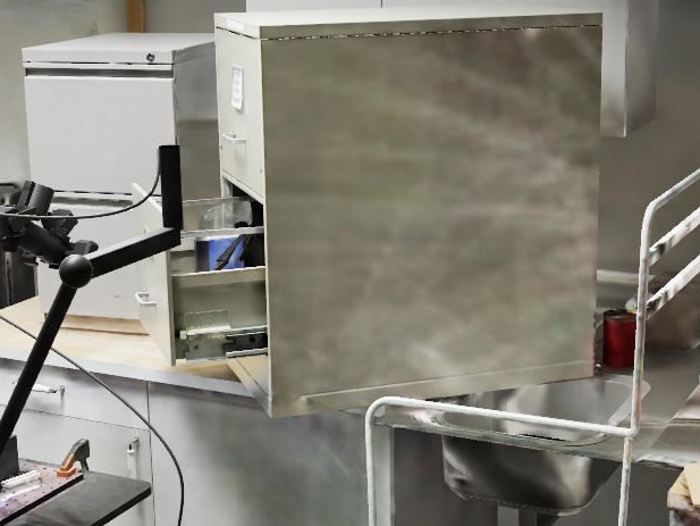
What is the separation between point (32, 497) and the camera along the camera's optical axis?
2.75 metres

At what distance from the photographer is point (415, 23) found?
2770mm

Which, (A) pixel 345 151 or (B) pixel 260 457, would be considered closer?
(A) pixel 345 151

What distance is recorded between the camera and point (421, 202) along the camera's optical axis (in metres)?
2.85

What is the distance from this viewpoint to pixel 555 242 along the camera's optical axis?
2.97m

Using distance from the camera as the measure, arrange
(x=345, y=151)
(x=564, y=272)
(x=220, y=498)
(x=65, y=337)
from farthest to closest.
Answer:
(x=65, y=337) > (x=220, y=498) > (x=564, y=272) > (x=345, y=151)

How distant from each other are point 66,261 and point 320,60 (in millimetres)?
880

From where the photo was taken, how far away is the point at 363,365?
2.89 meters

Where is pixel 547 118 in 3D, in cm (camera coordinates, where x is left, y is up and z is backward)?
(-39.8, 29.0, -290.1)

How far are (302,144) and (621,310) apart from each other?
884 millimetres

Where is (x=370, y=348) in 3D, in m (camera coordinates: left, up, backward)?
(-0.041, -0.171, -2.889)

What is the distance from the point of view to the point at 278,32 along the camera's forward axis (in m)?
2.69

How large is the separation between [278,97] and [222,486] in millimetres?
951

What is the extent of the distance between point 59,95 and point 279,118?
0.83 m

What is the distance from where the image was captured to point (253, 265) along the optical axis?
3.15 meters

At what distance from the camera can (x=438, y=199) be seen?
2.87 m

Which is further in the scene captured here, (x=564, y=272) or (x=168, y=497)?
(x=168, y=497)

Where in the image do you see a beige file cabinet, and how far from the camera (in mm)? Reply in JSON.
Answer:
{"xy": [426, 207], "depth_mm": 2860}
